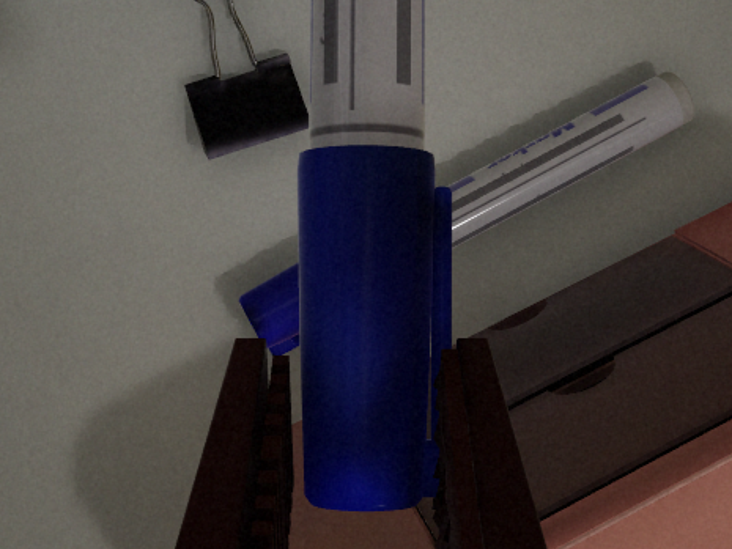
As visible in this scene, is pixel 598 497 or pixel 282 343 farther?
pixel 282 343

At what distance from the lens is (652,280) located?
303mm

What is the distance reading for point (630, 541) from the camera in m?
0.243

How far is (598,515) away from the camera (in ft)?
0.765

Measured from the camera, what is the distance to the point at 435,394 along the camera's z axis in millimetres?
144

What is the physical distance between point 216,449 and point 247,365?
0.016 meters

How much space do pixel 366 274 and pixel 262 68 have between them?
14.7 cm

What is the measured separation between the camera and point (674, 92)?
29.4 centimetres

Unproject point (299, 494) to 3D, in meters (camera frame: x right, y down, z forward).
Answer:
(-0.016, 0.053, 0.280)

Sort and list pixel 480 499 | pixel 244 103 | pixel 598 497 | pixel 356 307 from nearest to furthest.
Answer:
pixel 480 499 → pixel 356 307 → pixel 598 497 → pixel 244 103

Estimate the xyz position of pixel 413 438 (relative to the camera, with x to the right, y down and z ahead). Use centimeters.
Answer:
(0.6, 2.0, 14.1)

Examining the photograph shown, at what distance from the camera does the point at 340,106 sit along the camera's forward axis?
141 millimetres

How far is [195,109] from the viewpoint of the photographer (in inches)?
10.75

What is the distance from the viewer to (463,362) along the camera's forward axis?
0.139m

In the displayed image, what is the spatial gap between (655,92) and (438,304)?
6.73 inches

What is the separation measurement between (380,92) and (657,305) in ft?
0.555

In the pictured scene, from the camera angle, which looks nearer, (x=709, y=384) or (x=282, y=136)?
(x=709, y=384)
